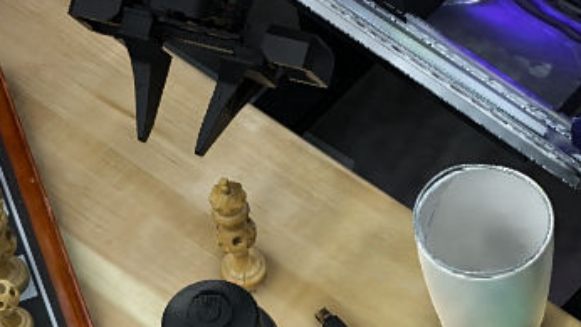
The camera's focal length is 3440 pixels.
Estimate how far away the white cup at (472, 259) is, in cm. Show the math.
Physical size ≈ 9.4 cm
Opposite edges: (420, 259), (552, 259)
Size in pixels = 552 - 420 = 132 px
Depth = focal length * physical size / size in pixels = 3440 * 9.4 / 132 = 245.0 cm
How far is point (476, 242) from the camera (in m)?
2.521
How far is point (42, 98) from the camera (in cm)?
266.6
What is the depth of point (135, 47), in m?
2.442
